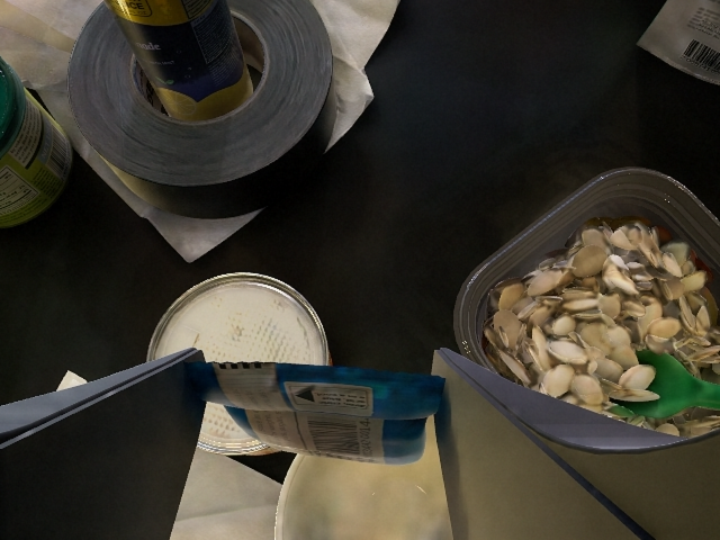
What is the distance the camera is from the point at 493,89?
0.399m

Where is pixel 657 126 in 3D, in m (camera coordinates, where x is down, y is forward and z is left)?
(-0.092, 0.389, -0.191)

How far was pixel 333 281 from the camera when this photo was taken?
1.181ft

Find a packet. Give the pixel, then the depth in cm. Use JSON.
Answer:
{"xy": [331, 396], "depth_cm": 12.0}

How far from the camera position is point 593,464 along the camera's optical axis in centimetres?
4.9

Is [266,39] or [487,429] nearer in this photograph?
[487,429]

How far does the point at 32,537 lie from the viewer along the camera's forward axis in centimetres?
6.5

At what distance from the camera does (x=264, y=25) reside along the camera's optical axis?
360mm

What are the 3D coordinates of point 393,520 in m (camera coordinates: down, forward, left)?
(0.129, 0.312, -0.017)

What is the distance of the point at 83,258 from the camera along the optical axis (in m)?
0.367

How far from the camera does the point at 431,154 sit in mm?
385

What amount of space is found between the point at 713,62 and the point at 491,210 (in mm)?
170

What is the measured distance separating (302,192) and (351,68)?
9.5 cm

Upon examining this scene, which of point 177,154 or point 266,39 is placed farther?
point 266,39

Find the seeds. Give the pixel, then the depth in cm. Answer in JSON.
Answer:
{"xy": [608, 383], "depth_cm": 29.1}

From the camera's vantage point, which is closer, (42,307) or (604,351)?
(604,351)

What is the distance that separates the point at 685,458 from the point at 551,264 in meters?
0.283

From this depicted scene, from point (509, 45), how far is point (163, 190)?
0.247m

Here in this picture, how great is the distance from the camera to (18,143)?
12.96 inches
